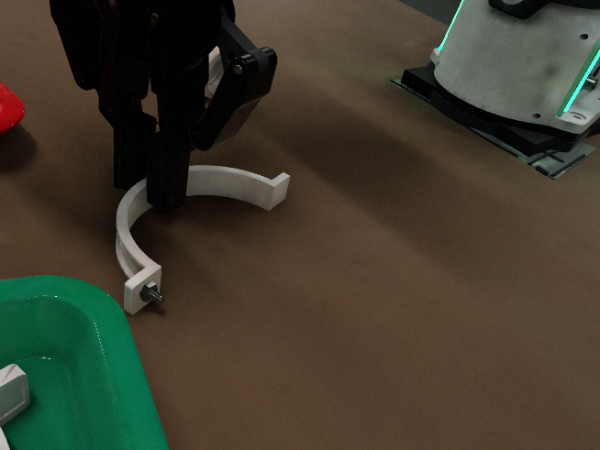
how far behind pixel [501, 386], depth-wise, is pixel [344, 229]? Roughly 0.081 m.
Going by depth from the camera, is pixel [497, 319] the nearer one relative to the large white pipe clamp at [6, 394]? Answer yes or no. No
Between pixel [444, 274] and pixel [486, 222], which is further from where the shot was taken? I think pixel [486, 222].
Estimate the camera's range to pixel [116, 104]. Somewhere near 0.305 m.
